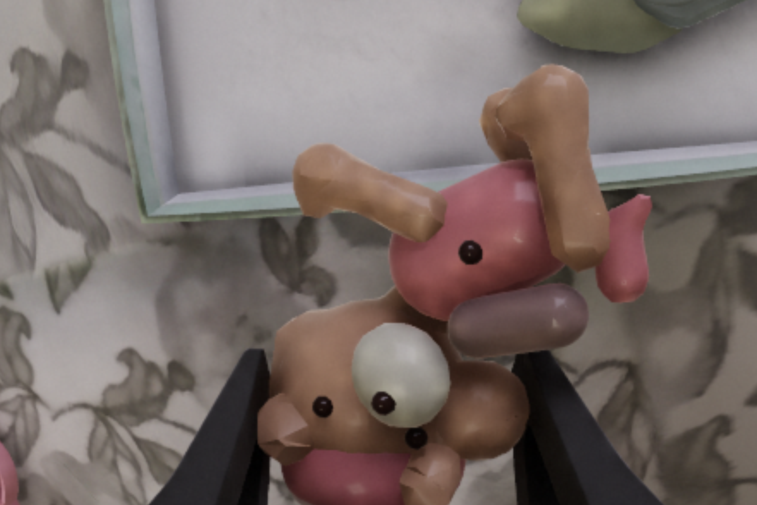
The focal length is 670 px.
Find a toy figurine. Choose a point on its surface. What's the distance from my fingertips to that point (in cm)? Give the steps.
Where the fingertips would meet: at (391, 361), depth ≈ 11.7 cm
Toy figurine: at (476, 261), depth ≈ 9.4 cm
Ahead = object depth − fingertip depth = 9.4 − 11.7 = -2.3 cm
Right of the fingertips ≈ 1.1 cm
Down from the fingertips ≈ -2.0 cm
Distance = √(ahead² + right² + down²) = √((-2.3)² + 1.1² + (-2.0)²) = 3.2 cm
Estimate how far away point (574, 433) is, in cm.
8.7
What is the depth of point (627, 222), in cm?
8.5
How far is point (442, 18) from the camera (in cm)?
19.4
